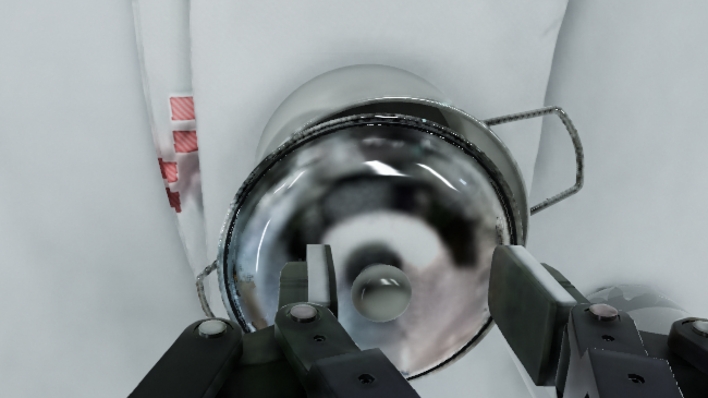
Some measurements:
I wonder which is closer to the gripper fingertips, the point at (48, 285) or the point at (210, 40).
The point at (210, 40)
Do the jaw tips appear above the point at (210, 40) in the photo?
No
